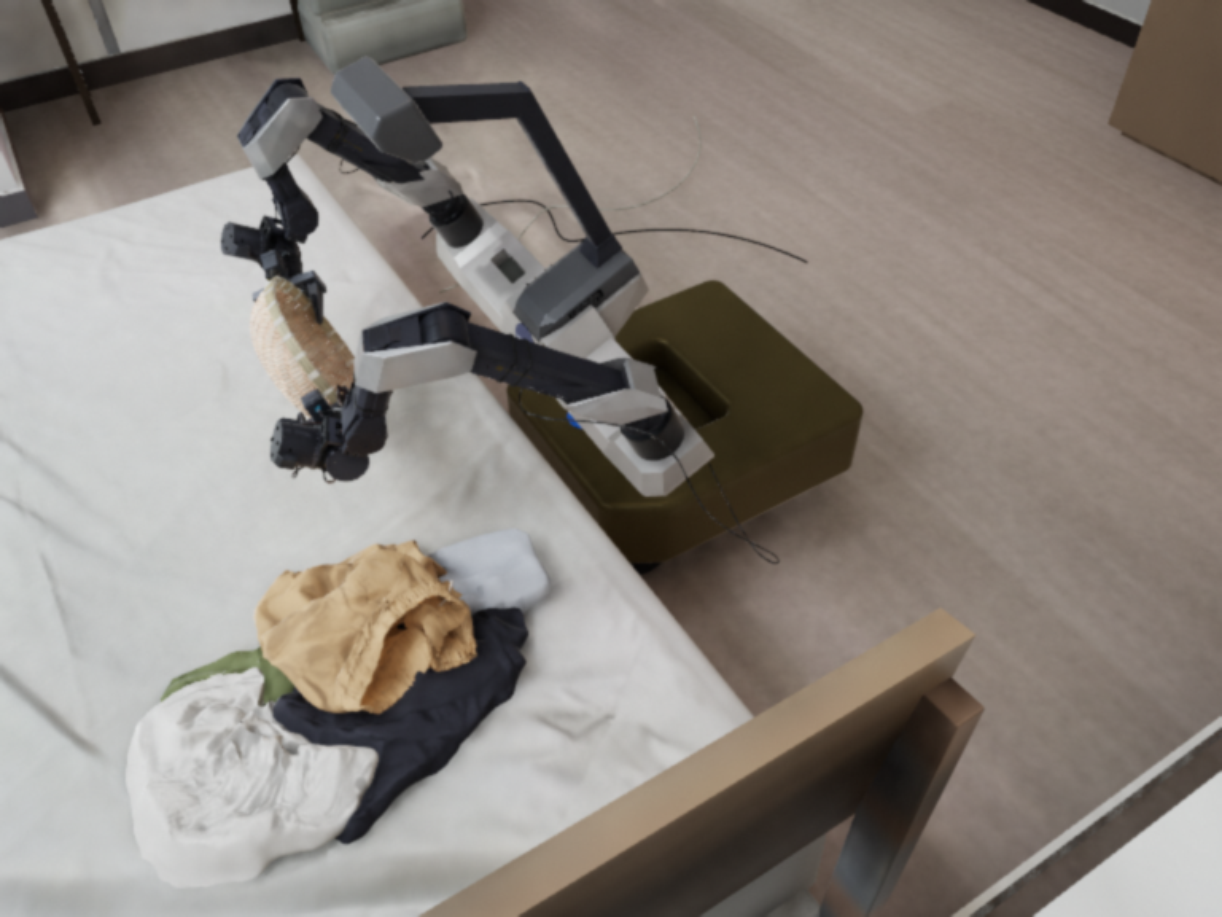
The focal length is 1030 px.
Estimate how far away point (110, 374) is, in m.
1.93
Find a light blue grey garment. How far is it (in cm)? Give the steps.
Position in the image: (511, 569)
Opposite edges: (455, 590), (540, 561)
Span in the image = sqrt((540 - 455)**2 + (590 - 561)**2) = 90 px
True span ~ 13.4 cm
Depth = focal length * true span / span in the image = 1030 * 13.4 / 90 = 153.4 cm
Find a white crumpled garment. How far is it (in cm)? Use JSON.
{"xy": [201, 788], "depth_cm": 131.4}
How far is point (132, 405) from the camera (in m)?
1.87
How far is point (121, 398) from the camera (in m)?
1.88
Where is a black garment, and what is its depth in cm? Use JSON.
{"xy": [412, 720], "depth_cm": 137.0}
